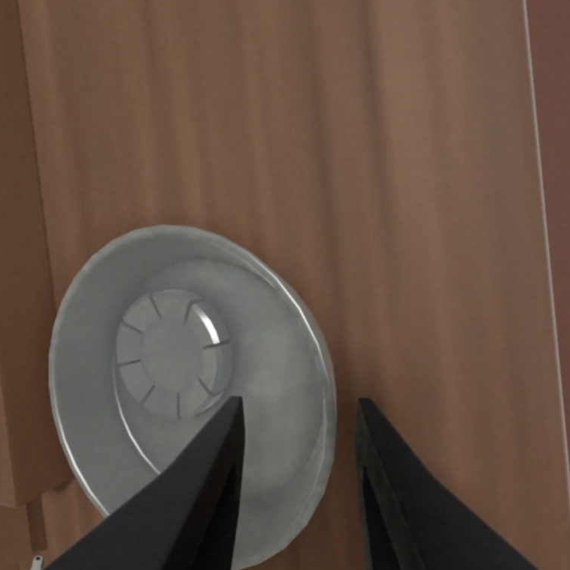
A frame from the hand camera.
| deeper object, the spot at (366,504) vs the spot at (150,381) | The spot at (150,381). |
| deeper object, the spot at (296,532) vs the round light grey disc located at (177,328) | The round light grey disc located at (177,328). |
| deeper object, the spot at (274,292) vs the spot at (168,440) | The spot at (168,440). |
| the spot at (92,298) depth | 15cm. |
